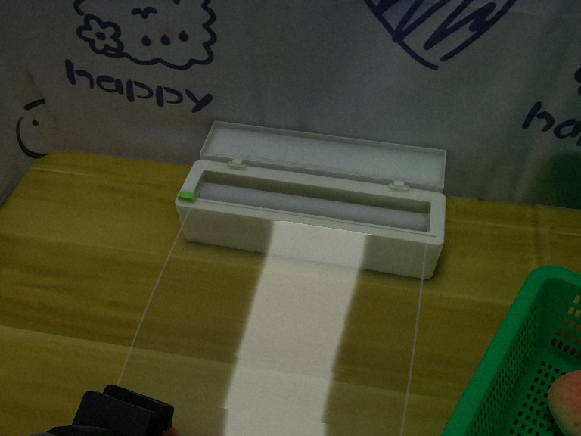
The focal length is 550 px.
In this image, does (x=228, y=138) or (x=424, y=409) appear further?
(x=228, y=138)

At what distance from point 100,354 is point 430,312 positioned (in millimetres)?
406

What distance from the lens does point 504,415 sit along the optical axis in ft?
1.954

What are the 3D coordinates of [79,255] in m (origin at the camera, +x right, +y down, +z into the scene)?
(-0.291, 0.052, 0.765)

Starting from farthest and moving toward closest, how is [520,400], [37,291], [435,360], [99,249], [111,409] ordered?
[99,249]
[37,291]
[435,360]
[520,400]
[111,409]

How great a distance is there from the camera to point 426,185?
73.3cm

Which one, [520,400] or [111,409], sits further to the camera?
[520,400]

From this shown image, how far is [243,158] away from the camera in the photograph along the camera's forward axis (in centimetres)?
78.9

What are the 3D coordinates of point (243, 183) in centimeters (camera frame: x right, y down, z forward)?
(-6.5, -4.8, 77.0)

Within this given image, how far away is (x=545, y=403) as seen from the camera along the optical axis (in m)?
0.607

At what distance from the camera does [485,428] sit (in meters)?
0.545

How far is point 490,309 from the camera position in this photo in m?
0.697

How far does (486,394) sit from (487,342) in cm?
16.1

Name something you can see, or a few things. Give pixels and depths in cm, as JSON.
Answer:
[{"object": "green plastic basket", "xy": [489, 392], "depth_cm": 52.2}]

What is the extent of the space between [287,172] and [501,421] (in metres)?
0.399

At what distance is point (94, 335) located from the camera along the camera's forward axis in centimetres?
67.9

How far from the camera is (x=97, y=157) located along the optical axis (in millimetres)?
904

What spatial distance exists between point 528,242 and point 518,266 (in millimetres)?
48
